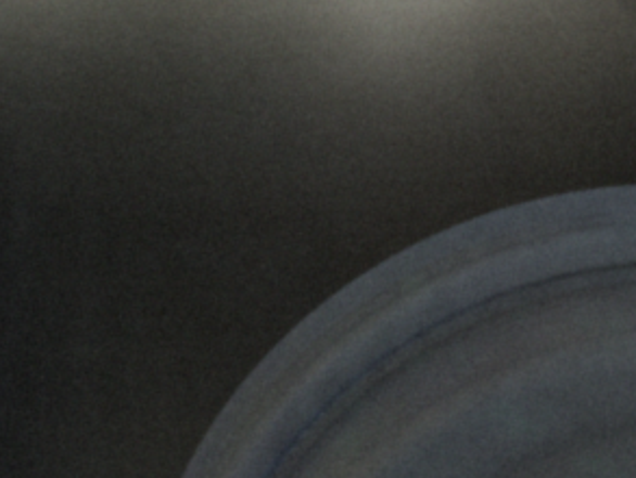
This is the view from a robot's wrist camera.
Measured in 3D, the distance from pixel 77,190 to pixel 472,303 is 19 centimetres.
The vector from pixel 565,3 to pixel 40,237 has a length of 11 centimetres.
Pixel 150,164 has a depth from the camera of 34 centimetres.
